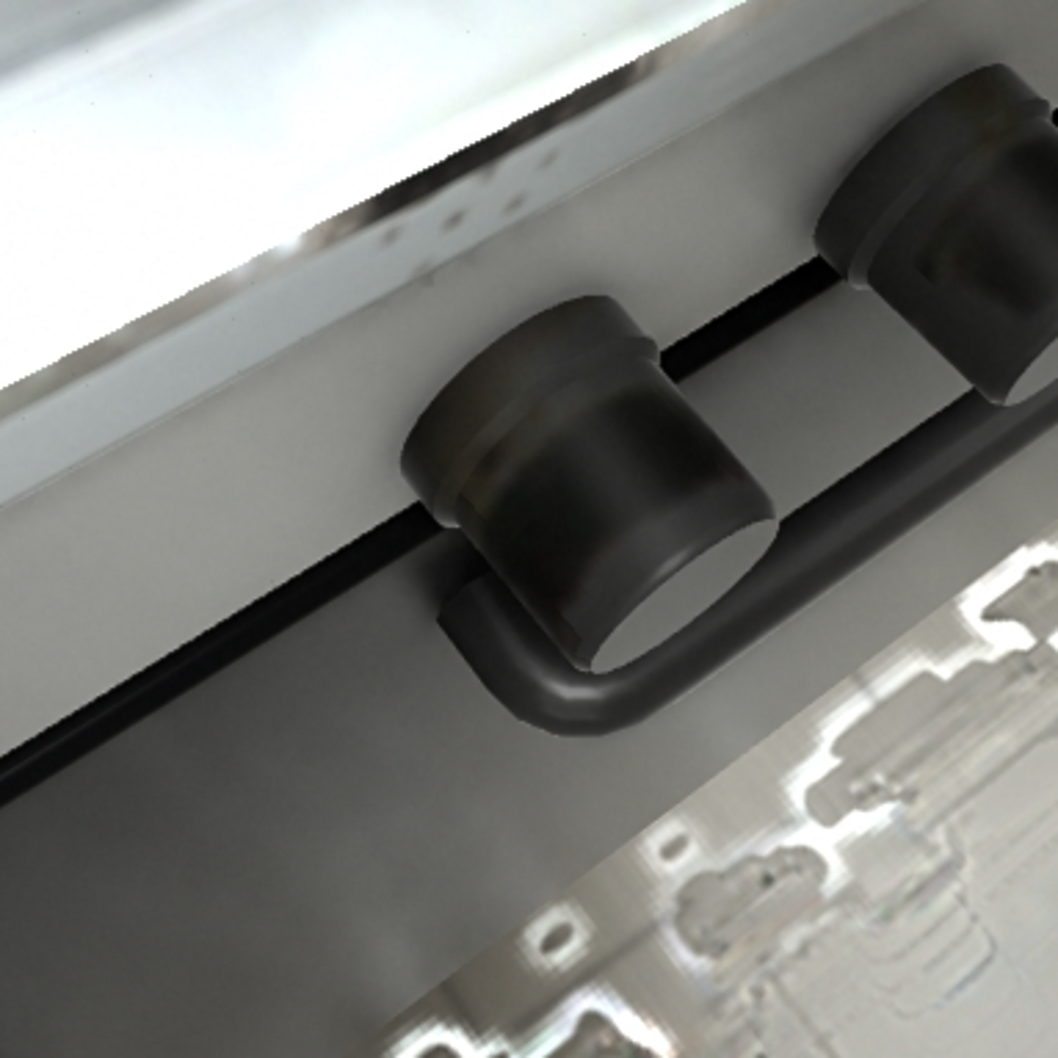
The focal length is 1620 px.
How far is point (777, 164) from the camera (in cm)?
22.6
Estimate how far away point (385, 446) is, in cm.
21.5
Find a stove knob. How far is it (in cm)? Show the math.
Position in the image: (581, 396)
Endpoints: (490, 563), (689, 403)
Span in the image = √((689 − 490)² + (563 − 403)²) = 255 px
Physical span ≈ 3.4 cm
Depth = focal length × physical span / span in the image = 1620 × 3.4 / 255 = 21.6 cm
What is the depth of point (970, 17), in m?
0.230
